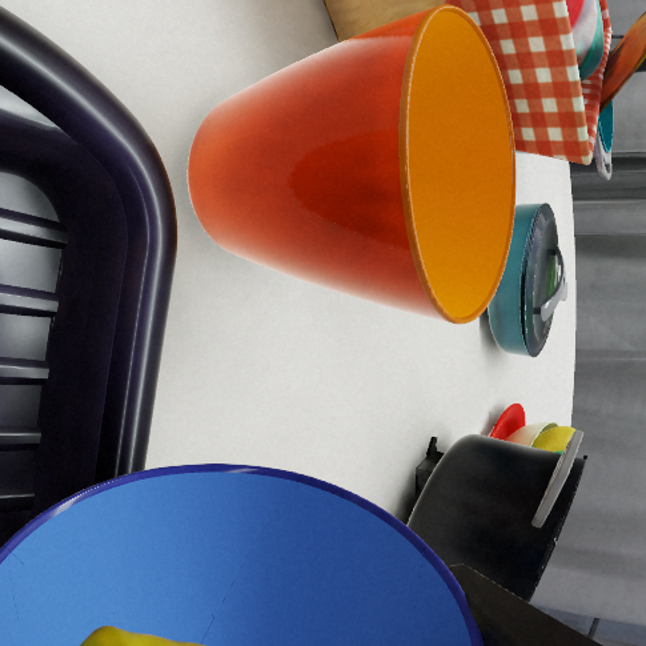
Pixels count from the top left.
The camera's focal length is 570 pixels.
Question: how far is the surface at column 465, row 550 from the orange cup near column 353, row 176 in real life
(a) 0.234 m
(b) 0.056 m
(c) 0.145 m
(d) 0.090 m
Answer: a

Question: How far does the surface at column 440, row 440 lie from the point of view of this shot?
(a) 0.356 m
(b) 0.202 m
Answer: a

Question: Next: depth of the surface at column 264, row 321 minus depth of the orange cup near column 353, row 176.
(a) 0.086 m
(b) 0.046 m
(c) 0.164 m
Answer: a

